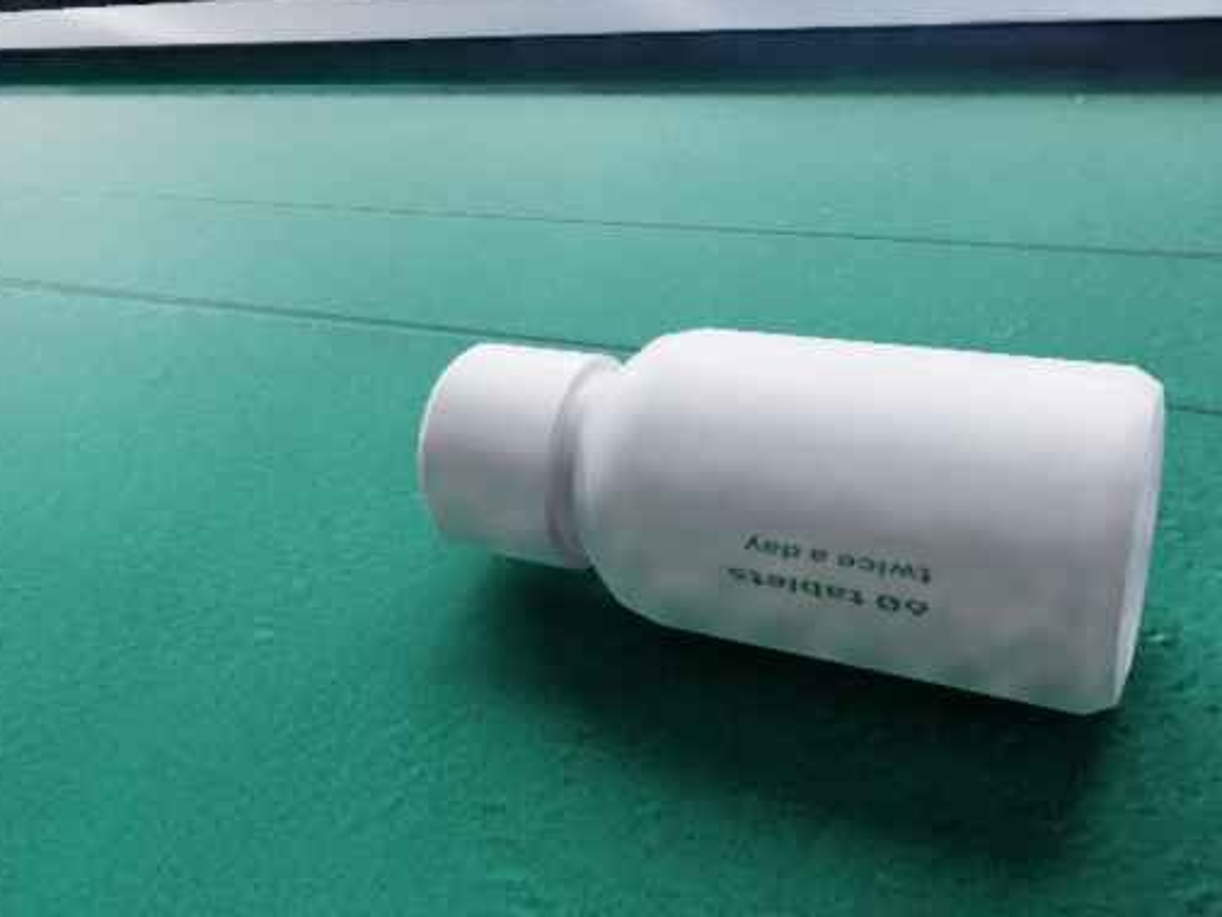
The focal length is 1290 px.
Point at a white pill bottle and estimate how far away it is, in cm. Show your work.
Location: (705, 460)
Edges: (419, 454), (1151, 545)
Span in pixels = √((1151 - 419)² + (545 - 454)²) = 738 px
True span ≈ 8.8 cm
Distance = focal length · true span / span in pixels = 1290 · 8.8 / 738 = 15.4 cm
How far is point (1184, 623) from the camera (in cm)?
16.1
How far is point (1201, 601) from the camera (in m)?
0.163
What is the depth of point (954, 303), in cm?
23.3
